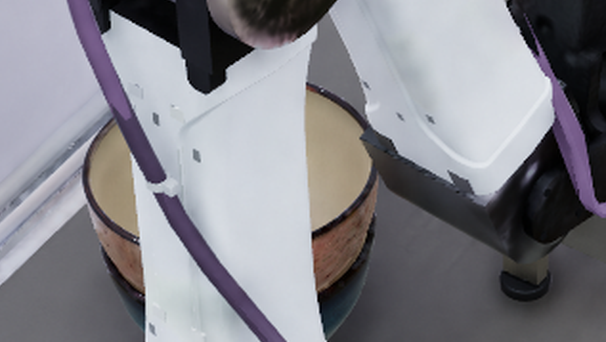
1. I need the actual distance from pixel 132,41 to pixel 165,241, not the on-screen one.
Close to 0.087 m.
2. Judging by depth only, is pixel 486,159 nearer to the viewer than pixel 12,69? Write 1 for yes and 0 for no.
1
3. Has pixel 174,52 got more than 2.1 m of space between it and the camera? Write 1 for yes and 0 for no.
0
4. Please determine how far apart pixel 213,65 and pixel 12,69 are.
Best guess: 0.547 m.
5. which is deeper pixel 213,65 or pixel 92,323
Pixel 92,323 lies farther out.
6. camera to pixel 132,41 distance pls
About 0.984 m from the camera.
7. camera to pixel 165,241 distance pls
Roughly 1.036 m.
